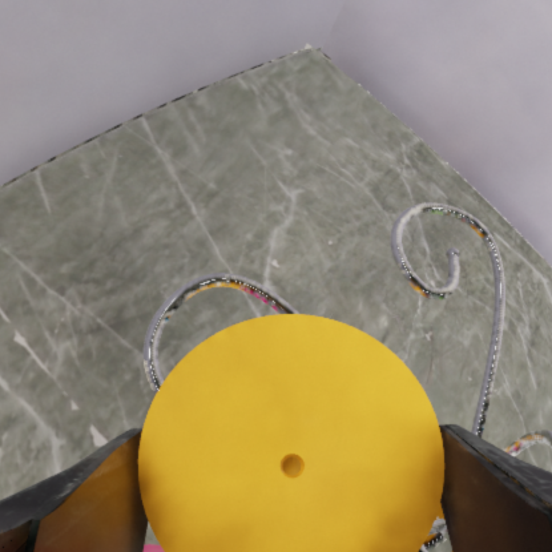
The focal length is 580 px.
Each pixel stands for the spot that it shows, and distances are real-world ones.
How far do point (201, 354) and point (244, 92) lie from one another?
2.223 feet

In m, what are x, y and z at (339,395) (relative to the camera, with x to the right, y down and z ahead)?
(0.016, 0.029, 0.141)

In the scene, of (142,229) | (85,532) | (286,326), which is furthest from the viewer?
(142,229)

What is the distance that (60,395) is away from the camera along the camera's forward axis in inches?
19.25

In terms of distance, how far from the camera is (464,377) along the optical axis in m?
0.621

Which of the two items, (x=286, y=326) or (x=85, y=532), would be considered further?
(x=286, y=326)

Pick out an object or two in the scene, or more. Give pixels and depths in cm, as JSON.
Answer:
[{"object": "yellow-orange wine glass", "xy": [330, 450], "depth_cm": 13.7}, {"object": "silver wine glass rack", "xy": [500, 306], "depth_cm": 23.3}]

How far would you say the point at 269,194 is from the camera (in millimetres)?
678

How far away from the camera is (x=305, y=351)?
14.3 centimetres

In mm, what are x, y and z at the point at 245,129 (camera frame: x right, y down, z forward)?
(-39, -186, 726)

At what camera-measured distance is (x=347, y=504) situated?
0.433 ft

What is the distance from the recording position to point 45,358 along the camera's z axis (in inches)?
19.80

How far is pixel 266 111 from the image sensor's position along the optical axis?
0.756m

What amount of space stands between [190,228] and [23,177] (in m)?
0.197

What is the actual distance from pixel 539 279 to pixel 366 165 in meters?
0.282

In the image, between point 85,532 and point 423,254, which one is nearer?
point 85,532

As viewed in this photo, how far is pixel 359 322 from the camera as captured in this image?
61.9 cm

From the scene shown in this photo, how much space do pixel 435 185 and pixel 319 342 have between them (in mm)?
679
